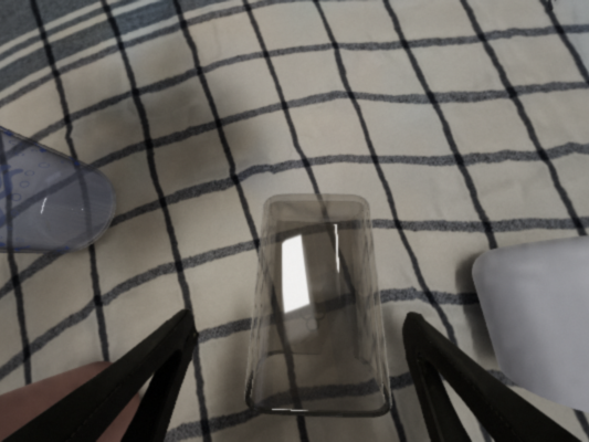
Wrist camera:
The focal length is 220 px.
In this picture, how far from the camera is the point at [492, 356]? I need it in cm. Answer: 13.7 centimeters.
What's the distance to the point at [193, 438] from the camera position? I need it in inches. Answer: 5.5 inches.
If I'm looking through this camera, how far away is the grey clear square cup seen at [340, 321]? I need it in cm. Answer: 9.0 centimeters.
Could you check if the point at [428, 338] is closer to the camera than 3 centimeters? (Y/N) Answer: N.
